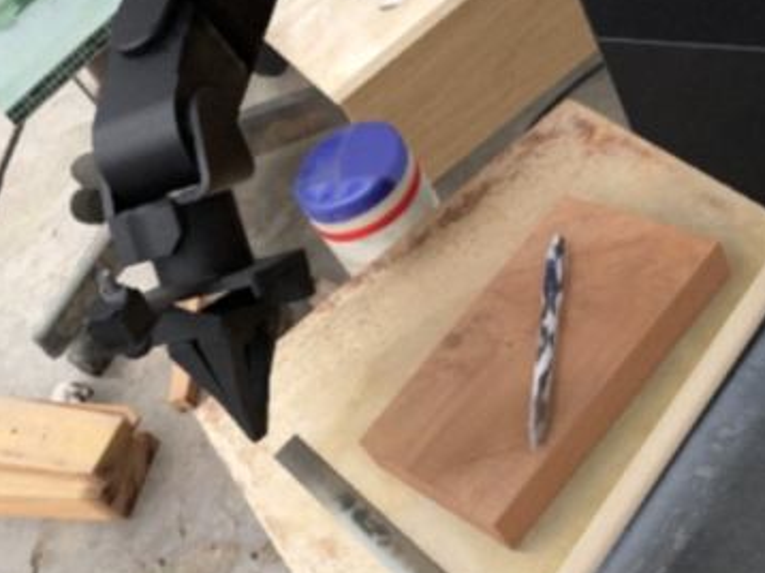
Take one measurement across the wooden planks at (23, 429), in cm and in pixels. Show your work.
Real span ≈ 9.6 cm
Opposite edges: (18, 474), (28, 399)
Span in pixels = √((28 − 18)² + (474 − 399)²) = 76 px
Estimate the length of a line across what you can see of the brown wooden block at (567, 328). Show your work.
Real span ≈ 19.7 cm
Opposite edges: (433, 500), (653, 220)
Span in pixels = √((653 − 433)² + (500 − 220)²) = 356 px
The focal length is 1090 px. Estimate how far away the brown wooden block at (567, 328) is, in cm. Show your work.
Distance = focal length × real span ÷ span in pixels = 1090 × 19.7 ÷ 356 = 60.3 cm
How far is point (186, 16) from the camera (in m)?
0.61
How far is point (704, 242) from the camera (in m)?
0.57
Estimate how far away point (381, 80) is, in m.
1.20
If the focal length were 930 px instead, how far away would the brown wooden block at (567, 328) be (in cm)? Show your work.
Distance = focal length × real span ÷ span in pixels = 930 × 19.7 ÷ 356 = 51.5 cm
